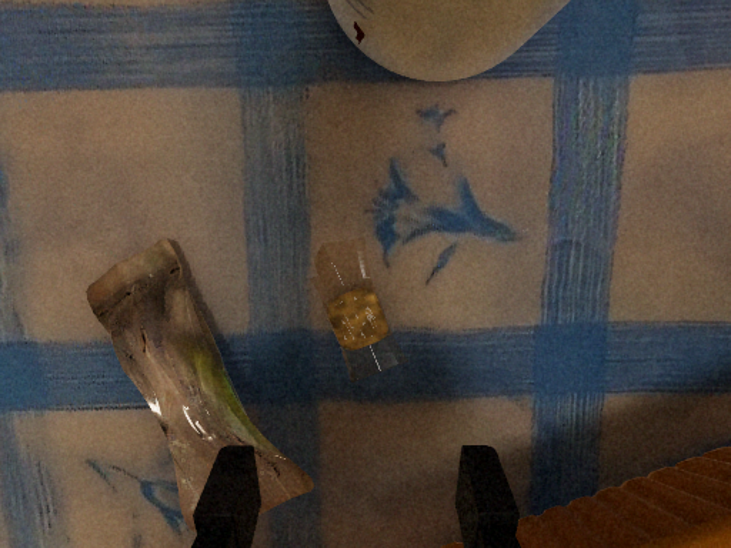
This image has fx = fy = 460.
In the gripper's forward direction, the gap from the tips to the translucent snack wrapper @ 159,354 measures 2.3 in.
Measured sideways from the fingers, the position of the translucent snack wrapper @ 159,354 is 2.7 in left.
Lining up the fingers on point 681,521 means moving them 4.0 in right and 1.9 in down.
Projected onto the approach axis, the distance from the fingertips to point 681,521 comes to 1.1 in.
